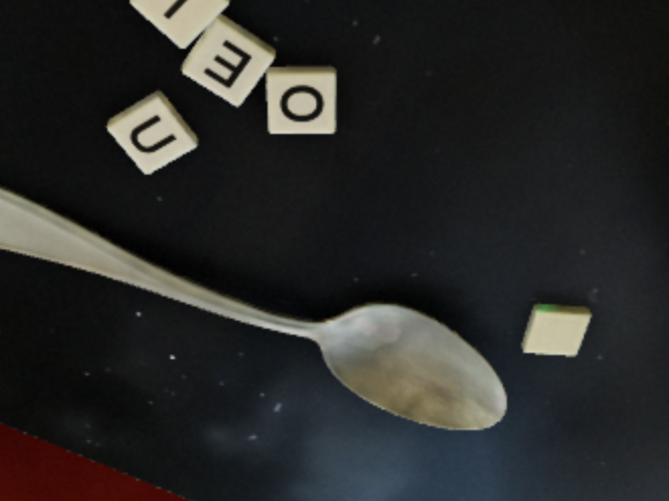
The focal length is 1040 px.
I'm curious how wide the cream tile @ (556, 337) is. Roughly 0.020 m
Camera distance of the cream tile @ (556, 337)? Roughly 0.342 m
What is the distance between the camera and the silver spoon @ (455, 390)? Roughly 0.348 m
